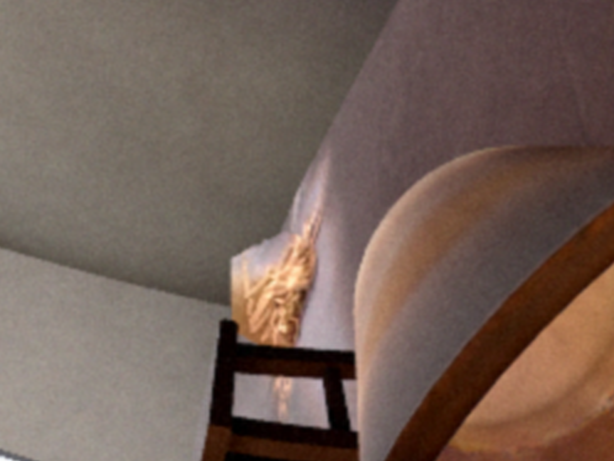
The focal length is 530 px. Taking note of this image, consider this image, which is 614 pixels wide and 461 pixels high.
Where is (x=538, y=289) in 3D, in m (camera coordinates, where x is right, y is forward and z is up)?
(0.045, 0.097, -0.012)

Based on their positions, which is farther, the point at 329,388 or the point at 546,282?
the point at 329,388

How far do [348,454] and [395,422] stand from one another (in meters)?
0.48

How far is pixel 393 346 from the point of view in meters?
0.17

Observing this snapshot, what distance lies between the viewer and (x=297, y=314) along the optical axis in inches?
61.99

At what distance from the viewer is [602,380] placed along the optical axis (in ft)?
1.09

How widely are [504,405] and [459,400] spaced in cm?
29.3

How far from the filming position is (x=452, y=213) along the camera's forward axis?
20.7 centimetres

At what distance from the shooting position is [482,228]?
167 mm

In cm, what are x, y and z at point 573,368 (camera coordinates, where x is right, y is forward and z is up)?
(19.4, 35.0, -10.6)

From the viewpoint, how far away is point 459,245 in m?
0.17

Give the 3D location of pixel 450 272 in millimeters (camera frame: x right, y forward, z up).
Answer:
(44, 161, -13)

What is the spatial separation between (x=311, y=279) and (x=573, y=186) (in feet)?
4.48

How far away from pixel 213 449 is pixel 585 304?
411 mm

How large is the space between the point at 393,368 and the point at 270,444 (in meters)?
0.46

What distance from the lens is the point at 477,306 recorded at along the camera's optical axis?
0.420ft

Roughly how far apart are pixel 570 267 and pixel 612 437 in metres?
0.28

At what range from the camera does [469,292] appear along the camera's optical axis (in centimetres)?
13.8

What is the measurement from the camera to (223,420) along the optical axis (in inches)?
21.33
